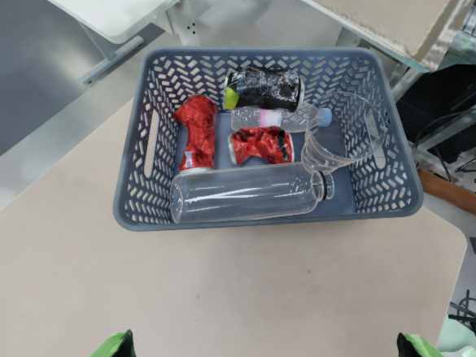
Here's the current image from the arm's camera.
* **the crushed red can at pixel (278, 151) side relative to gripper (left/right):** right
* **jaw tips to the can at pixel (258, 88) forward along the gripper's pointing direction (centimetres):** 19.5
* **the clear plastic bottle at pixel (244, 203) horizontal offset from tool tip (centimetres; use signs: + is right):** -2.2
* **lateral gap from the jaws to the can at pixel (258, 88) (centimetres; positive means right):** -0.5
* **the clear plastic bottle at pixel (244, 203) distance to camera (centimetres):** 26.4
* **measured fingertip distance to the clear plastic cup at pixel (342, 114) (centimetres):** 28.3
